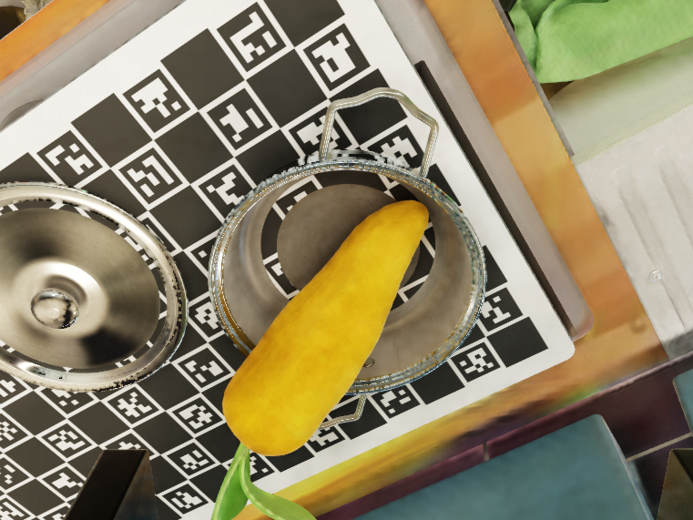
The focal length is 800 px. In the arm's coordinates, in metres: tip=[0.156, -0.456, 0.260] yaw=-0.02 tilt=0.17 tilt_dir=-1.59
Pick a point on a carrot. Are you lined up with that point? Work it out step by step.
Carrot: pixel (361, 283)
Spot straight below the gripper: (393, 131)
Gap right in the picture ≈ -0.012 m
Gap up in the picture ≈ -0.044 m
Picture right, in the arm's axes = (cos(yaw), sin(yaw)) = (cos(-0.02), sin(-0.02)) = (1.000, -0.020)
Picture up, in the arm's axes = (-sin(yaw), cos(yaw)) = (0.020, 1.000)
Move = gap right × picture right + gap up × picture up = -0.012 × (1.000, -0.020) + (-0.044) × (0.020, 1.000) = (-0.013, -0.044) m
Goal = tip + move = (0.156, -0.456) + (-0.013, -0.044) = (0.143, -0.500) m
Distance to move = √((-0.013)² + (-0.044)²) = 0.046 m
Lined up (within 0.02 m)? 0.046 ≥ 0.02, so no
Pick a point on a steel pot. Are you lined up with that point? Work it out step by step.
Steel pot: pixel (420, 332)
Spot straight below the gripper: (393, 131)
Gap right in the picture ≈ 0.012 m
Gap up in the picture ≈ -0.081 m
Picture right, in the arm's axes = (cos(yaw), sin(yaw)) = (cos(-0.02), sin(-0.02)) = (1.000, -0.020)
Picture up, in the arm's axes = (-sin(yaw), cos(yaw)) = (0.020, 1.000)
Move = gap right × picture right + gap up × picture up = 0.012 × (1.000, -0.020) + (-0.081) × (0.020, 1.000) = (0.010, -0.081) m
Goal = tip + move = (0.156, -0.456) + (0.010, -0.081) = (0.166, -0.537) m
Distance to move = √(0.010² + (-0.081)²) = 0.082 m
Lined up (within 0.02 m)? 0.082 ≥ 0.02, so no
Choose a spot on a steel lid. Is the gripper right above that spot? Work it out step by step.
Steel lid: pixel (46, 309)
Spot straight below the gripper: (393, 131)
Gap right in the picture ≈ -0.133 m
Gap up in the picture ≈ -0.065 m
Picture right, in the arm's axes = (cos(yaw), sin(yaw)) = (cos(-0.02), sin(-0.02)) = (1.000, -0.020)
Picture up, in the arm's axes = (-sin(yaw), cos(yaw)) = (0.020, 1.000)
Move = gap right × picture right + gap up × picture up = -0.133 × (1.000, -0.020) + (-0.065) × (0.020, 1.000) = (-0.134, -0.062) m
Goal = tip + move = (0.156, -0.456) + (-0.134, -0.062) = (0.022, -0.518) m
Distance to move = √((-0.134)² + (-0.062)²) = 0.148 m
Lined up (within 0.02 m)? 0.148 ≥ 0.02, so no
